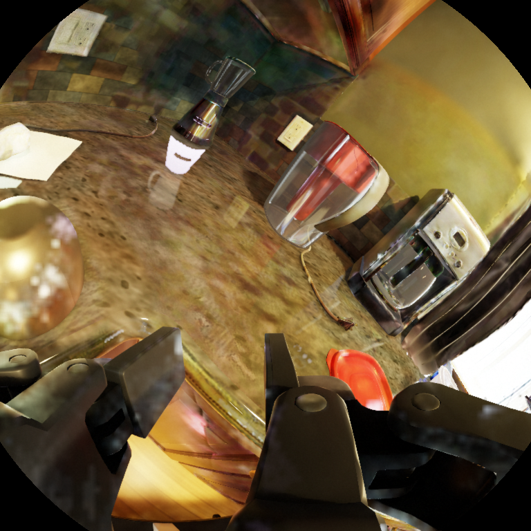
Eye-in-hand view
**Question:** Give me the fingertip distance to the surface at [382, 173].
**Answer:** 34.7 centimeters

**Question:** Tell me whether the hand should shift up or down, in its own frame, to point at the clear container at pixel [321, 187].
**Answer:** up

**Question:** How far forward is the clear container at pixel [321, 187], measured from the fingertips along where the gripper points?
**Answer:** 29.2 centimeters

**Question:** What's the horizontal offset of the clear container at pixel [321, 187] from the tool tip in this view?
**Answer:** 11.4 centimeters right

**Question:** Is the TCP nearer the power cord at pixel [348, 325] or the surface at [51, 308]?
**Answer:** the surface at [51, 308]

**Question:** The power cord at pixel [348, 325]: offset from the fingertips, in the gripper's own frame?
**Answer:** 15.8 centimeters right, 7.5 centimeters down, 27.2 centimeters forward

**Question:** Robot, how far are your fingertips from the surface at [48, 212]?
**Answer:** 15.9 centimeters

